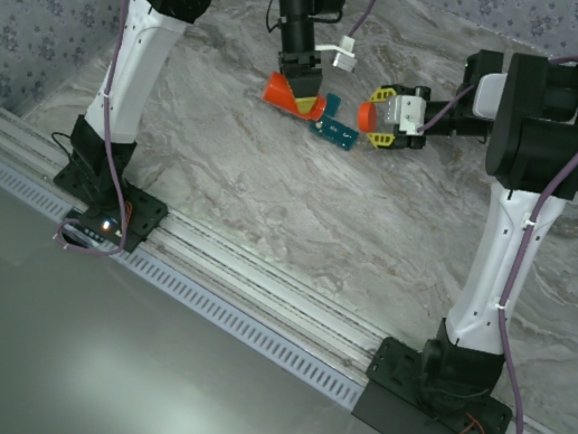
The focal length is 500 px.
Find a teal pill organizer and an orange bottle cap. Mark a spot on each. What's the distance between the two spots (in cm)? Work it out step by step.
Teal pill organizer: at (350, 135), depth ≈ 89.2 cm
Orange bottle cap: at (365, 116), depth ≈ 84.2 cm
Difference in the image plane ≈ 2.7 cm
Depth difference = 89.2 − 84.2 = 5.0 cm
Straight-line distance = √(difference in the image plane² + depth difference²) = √(2.7² + 5.0²) = 5.7 cm
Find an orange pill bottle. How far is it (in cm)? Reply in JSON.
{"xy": [275, 85], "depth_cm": 83.2}
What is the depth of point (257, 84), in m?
0.977
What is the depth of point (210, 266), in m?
0.800
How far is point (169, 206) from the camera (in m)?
0.849
